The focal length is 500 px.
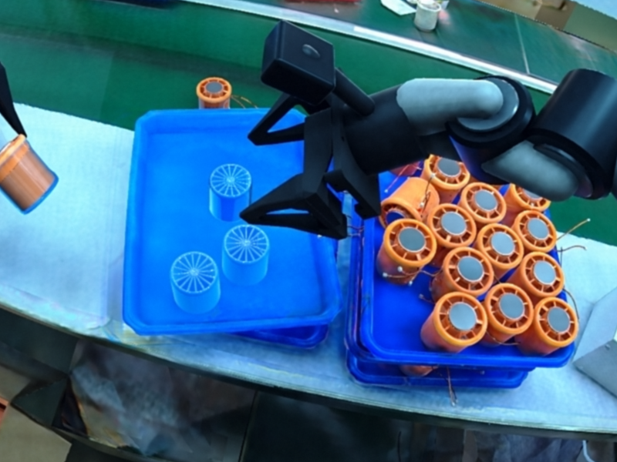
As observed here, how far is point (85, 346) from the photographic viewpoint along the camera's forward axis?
0.93m

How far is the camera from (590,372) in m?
0.64

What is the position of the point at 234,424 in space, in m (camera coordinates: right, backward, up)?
(-0.144, -0.919, -0.378)

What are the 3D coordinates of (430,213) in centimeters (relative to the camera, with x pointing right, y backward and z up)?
(13.3, -53.5, 1.8)

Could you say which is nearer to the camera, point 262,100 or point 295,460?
point 262,100

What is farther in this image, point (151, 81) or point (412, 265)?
point (151, 81)

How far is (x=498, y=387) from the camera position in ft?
1.97

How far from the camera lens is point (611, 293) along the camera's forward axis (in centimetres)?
66.5

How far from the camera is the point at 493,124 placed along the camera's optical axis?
27.3 centimetres

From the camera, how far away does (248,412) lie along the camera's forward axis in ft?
3.06

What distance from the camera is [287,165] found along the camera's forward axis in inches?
27.70

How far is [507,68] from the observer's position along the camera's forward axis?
1035 millimetres

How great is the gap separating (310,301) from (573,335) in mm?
305

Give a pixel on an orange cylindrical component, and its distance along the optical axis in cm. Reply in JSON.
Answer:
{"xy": [209, 98], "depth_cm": 76.8}

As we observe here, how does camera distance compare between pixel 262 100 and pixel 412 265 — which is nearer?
pixel 412 265

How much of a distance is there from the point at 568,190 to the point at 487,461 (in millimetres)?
886

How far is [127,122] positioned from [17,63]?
12.41 inches

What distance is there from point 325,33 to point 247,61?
19.9cm
